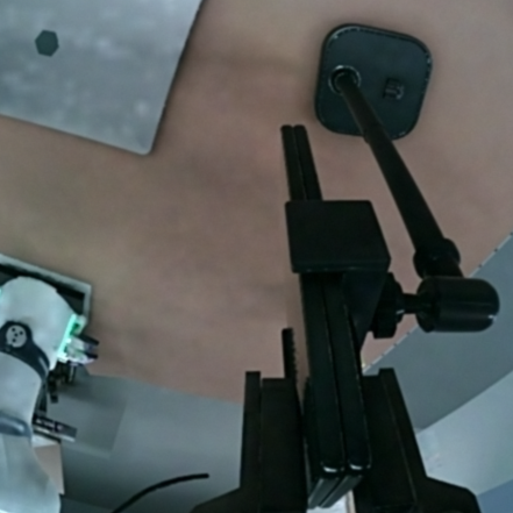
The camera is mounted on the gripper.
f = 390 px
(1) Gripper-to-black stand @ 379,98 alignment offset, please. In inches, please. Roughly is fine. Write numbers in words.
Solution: right by four inches; up by two inches
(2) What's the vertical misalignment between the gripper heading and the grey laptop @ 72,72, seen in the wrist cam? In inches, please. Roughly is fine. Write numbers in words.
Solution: up by four inches
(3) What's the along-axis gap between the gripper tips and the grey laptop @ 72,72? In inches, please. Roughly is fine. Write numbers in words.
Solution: thirteen inches
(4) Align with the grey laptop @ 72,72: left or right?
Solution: left
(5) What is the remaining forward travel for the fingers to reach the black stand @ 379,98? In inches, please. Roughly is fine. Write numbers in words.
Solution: thirteen inches
